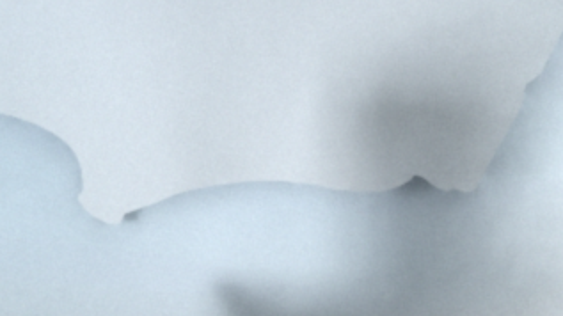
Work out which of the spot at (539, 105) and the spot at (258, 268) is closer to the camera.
Closer: the spot at (539, 105)

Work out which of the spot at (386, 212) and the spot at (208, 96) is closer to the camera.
Closer: the spot at (208, 96)

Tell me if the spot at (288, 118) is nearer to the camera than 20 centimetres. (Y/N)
Y.

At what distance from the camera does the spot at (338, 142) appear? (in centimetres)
Roughly 10.4 centimetres from the viewpoint.

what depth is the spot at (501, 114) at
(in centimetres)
Its depth is about 9.9 centimetres.

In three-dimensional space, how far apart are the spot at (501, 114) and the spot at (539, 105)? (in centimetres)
Somewhere around 1.5 centimetres.

